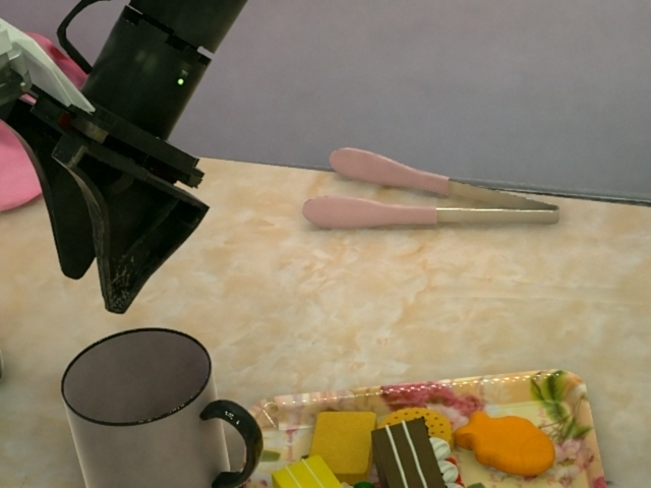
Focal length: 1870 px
camera range to the grey mug near column 151, row 424 - 42 in
shallower of the point at column 79, row 117 and the point at column 337, row 0 - The point at column 79, row 117
the grey mug near column 151, row 424 / the point at column 120, row 449 distance - 1 in
depth to the orange toy food near column 528, row 444 - 44 in
distance from camera to the point at column 292, row 7 - 57 in
the point at column 481, row 267 depth - 51 in
true distance the orange toy food near column 528, row 444 to the point at column 292, row 7 - 18 in
distance between the point at column 166, row 257 and the point at column 79, row 117 - 4 in
